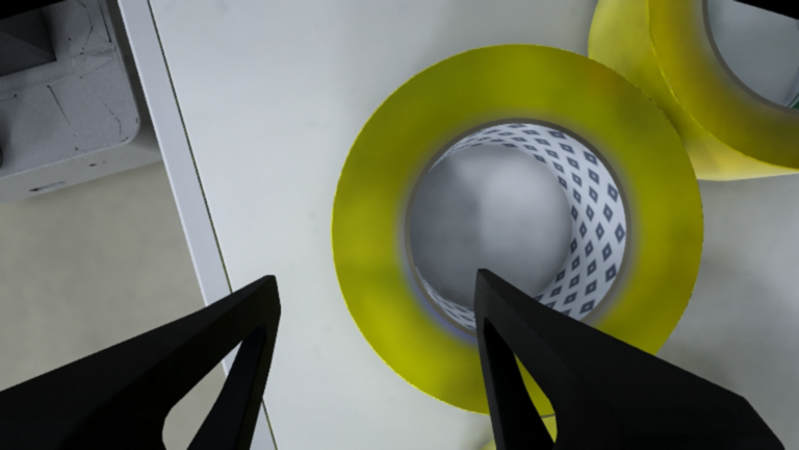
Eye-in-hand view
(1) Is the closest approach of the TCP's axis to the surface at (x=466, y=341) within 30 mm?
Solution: No.
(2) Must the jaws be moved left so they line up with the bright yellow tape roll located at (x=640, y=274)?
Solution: No.
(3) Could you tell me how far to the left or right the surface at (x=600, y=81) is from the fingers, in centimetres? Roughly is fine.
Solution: Right 8 cm.
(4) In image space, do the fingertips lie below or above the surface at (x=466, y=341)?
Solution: Above.
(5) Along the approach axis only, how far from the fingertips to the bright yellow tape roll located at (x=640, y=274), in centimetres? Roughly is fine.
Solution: 2 cm.
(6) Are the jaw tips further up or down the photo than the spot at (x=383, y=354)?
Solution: Up.
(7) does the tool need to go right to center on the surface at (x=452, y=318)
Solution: Yes.
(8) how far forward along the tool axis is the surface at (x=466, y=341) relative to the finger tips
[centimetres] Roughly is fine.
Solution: 1 cm.
